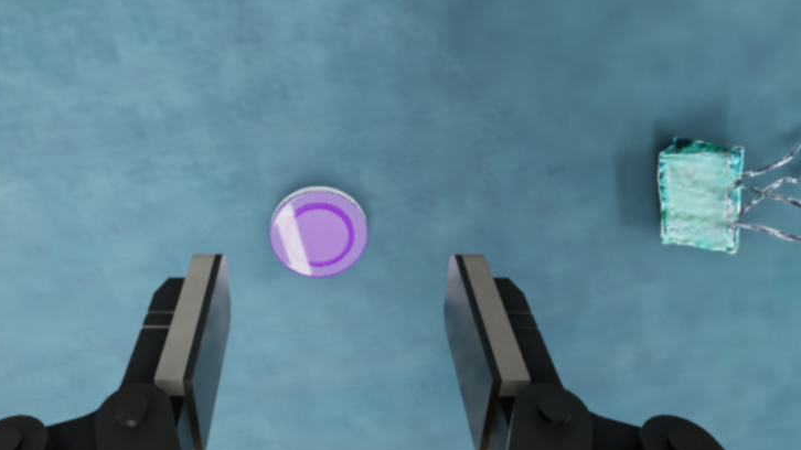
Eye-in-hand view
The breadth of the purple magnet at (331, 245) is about 1.2 inches.
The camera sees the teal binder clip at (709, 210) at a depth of 7.2 inches.
